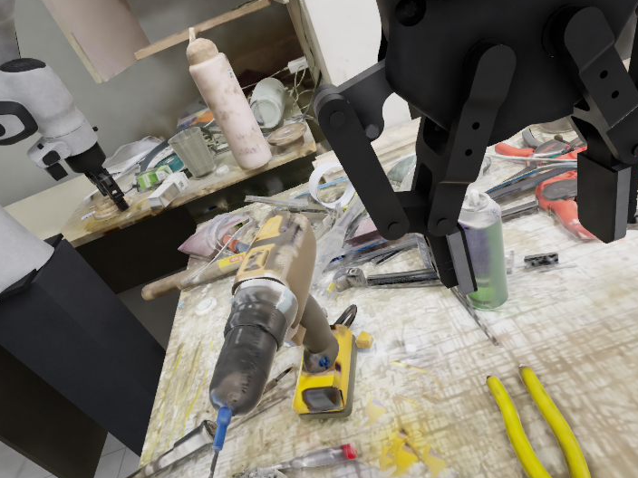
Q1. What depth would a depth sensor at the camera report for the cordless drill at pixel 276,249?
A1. Looks like 0.352 m.

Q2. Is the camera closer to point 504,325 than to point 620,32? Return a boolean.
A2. False

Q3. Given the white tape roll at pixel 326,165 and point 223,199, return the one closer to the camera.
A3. It's the white tape roll at pixel 326,165.

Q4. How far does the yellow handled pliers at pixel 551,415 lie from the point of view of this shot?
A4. The camera is 0.351 m from the yellow handled pliers at pixel 551,415.

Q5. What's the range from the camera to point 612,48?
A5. Point 612,48 sits about 0.120 m away.

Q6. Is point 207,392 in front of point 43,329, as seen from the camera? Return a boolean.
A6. True

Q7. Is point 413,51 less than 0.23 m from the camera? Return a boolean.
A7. True

